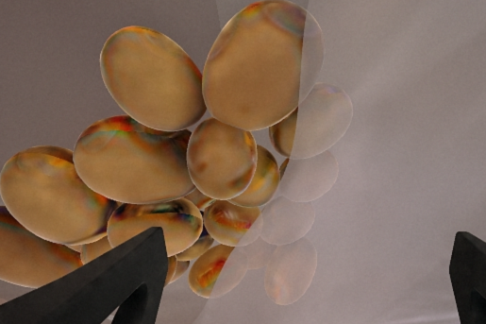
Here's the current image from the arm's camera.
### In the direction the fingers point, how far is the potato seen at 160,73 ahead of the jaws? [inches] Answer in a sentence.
The potato seen at 160,73 lies ahead of the gripper tips, along the gripper axis, by 4.3 in.

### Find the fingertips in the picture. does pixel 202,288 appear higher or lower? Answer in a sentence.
In the picture, pixel 202,288 appears lower than the fingertips.

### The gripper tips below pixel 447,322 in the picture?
No.

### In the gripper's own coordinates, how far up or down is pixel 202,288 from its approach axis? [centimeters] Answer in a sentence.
The up/down offset of pixel 202,288 from the tool axis, in the tool frame, is 16.4 cm down.

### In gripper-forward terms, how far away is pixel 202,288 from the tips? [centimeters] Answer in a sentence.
To be level with pixel 202,288, the gripper must still advance 14.1 cm.

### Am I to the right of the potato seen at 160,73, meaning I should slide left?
Yes

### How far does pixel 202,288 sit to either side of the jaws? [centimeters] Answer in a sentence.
I need to move sideways to line up with pixel 202,288, and the move is 7.8 cm to the left.

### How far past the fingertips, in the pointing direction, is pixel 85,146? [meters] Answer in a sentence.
The axial distance from the jaws to pixel 85,146 is 0.119 m.

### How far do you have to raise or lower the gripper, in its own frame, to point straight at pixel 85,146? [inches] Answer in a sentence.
The gripper's vertical error to pixel 85,146, expressed in its own frame, is 1.3 in down.

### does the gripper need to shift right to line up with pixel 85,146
No

